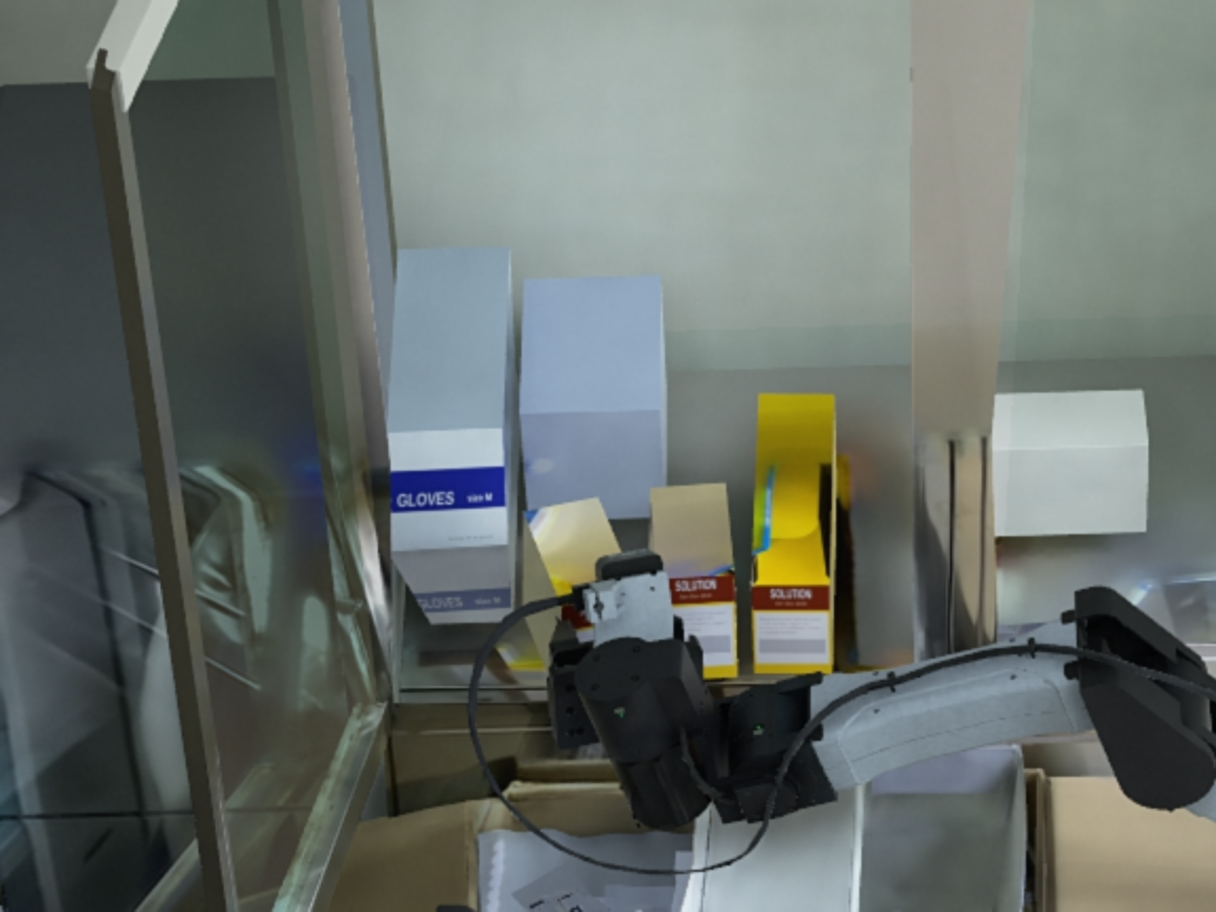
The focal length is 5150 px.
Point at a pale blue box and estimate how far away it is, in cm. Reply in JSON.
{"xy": [606, 393], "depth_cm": 362.6}
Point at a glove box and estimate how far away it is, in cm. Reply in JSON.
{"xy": [469, 495], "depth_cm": 358.4}
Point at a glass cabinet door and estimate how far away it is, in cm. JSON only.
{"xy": [245, 224], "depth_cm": 304.7}
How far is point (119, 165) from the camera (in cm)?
275.7
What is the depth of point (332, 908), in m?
3.55
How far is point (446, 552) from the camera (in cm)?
360.8
